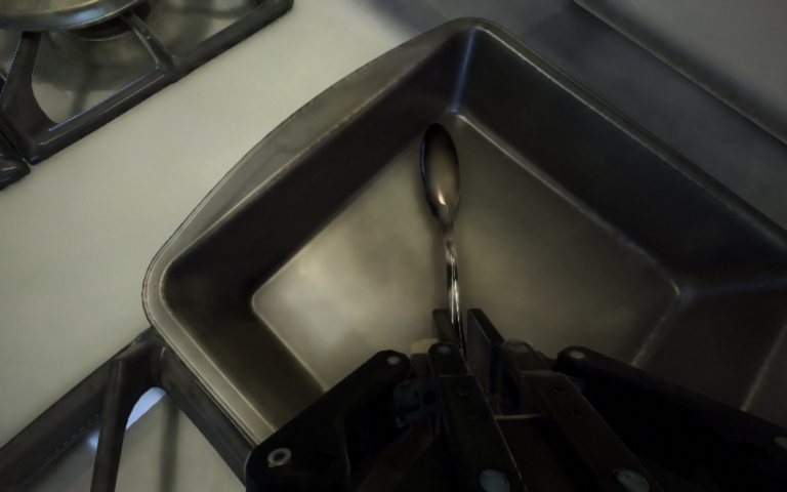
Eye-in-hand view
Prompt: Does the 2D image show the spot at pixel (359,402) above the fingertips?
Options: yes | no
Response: no

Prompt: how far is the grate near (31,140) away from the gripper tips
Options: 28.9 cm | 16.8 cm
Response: 28.9 cm

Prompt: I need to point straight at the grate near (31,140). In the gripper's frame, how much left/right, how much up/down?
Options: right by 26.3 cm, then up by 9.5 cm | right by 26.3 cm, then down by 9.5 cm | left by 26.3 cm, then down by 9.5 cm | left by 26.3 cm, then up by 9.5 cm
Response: left by 26.3 cm, then up by 9.5 cm

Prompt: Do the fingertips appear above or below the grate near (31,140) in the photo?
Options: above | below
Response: below

